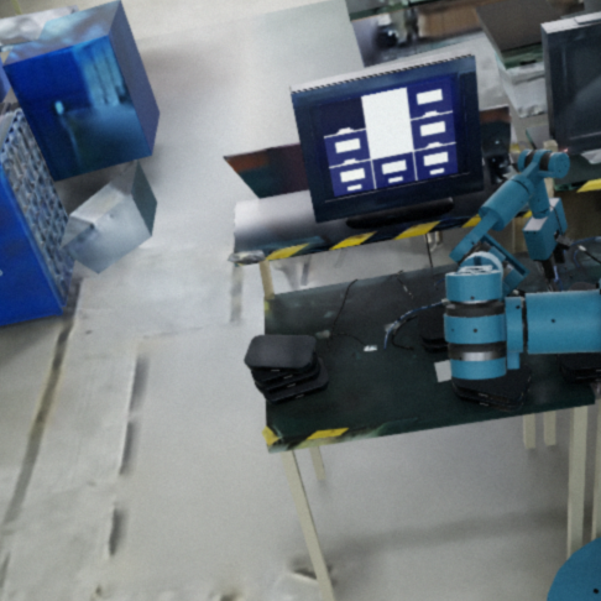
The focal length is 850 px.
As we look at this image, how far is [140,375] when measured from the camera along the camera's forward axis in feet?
11.211

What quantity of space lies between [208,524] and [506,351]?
1.613m

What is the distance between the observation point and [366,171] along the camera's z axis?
2.252 meters

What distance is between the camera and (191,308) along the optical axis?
3.697 m

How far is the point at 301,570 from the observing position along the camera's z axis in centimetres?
258.6

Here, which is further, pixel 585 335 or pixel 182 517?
pixel 182 517

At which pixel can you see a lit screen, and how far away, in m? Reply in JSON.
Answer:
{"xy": [375, 165], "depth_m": 2.244}

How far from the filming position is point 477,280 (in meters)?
1.411

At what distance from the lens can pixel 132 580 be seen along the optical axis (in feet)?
8.747

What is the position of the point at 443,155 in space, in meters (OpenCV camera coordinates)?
(0.373, -0.380, 2.241)

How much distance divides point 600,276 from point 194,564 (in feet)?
4.894

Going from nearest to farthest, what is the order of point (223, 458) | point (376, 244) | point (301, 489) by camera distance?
point (301, 489)
point (223, 458)
point (376, 244)

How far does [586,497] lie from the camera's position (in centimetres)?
260.7

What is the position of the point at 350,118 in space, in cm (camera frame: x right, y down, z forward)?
(12.7, -46.3, 216.8)

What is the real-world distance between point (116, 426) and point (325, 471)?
2.827 ft

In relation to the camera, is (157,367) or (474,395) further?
(157,367)

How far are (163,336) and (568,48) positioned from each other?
2039 mm

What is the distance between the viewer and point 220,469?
295.7 cm
